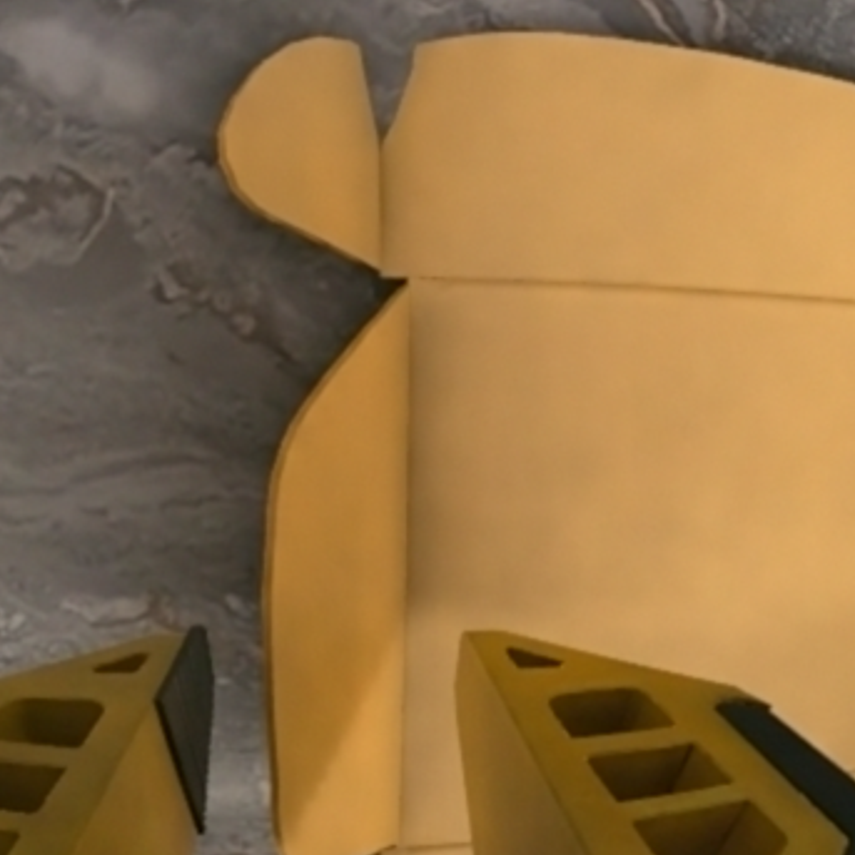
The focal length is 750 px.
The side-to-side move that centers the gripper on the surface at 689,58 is six centimetres right.
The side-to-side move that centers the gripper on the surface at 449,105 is two centimetres right.
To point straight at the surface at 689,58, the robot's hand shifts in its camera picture up.
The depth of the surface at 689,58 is ten centimetres.
